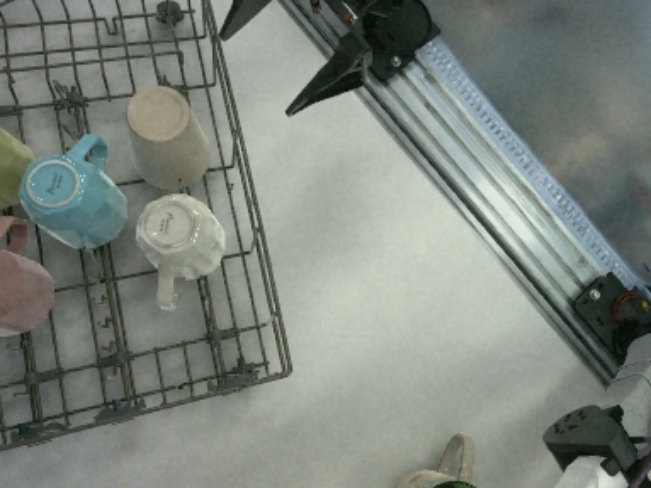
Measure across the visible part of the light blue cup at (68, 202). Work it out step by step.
Actual size ≈ 8.5 cm
Edges: (33, 220), (111, 180)
Apparent size = √((111 − 33)² + (220 − 180)²) = 88 px
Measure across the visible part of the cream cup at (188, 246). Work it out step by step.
Actual size ≈ 8.5 cm
Edges: (148, 259), (224, 235)
Apparent size = √((224 − 148)² + (259 − 235)²) = 80 px
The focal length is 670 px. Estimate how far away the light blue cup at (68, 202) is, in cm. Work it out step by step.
Distance = focal length × actual size / apparent size = 670 × 8.5 / 88 = 64.7 cm
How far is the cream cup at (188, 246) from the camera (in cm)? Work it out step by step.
Distance = focal length × actual size / apparent size = 670 × 8.5 / 80 = 71.2 cm
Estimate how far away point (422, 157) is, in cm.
95.4
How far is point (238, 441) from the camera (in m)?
0.781
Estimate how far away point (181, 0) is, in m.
0.891
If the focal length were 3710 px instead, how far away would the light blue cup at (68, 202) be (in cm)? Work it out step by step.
Distance = focal length × actual size / apparent size = 3710 × 8.5 / 88 = 358.4 cm
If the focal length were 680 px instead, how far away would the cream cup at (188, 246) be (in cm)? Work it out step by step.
Distance = focal length × actual size / apparent size = 680 × 8.5 / 80 = 72.2 cm
